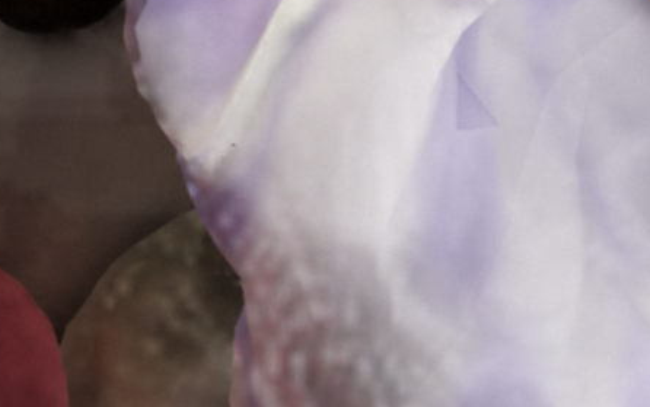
The spot at pixel column 70, row 307 from the spot at pixel column 338, row 187, distance?
A: 102 millimetres
B: 69 millimetres

A

Estimate depth: the spot at pixel column 98, row 50.
A: 199 millimetres
B: 798 millimetres
C: 399 millimetres
D: 100 millimetres

A

Estimate depth: the spot at pixel column 149, row 248.
A: 176 millimetres
B: 113 millimetres

A

Please report the distance between the lens and the spot at pixel column 631, row 25.
A: 13 millimetres
B: 28 millimetres
C: 59 millimetres
D: 127 millimetres

D

What distance separates the spot at pixel column 70, row 307 from the camera?
A: 277 millimetres
B: 141 millimetres
C: 198 millimetres

C

Depth to the spot at pixel column 128, row 121, please.
A: 199 millimetres
B: 791 millimetres
C: 1575 millimetres
D: 397 millimetres

A

How far away does the spot at pixel column 338, row 187 sit from the point where this was shot?
A: 220 millimetres
B: 106 millimetres

B

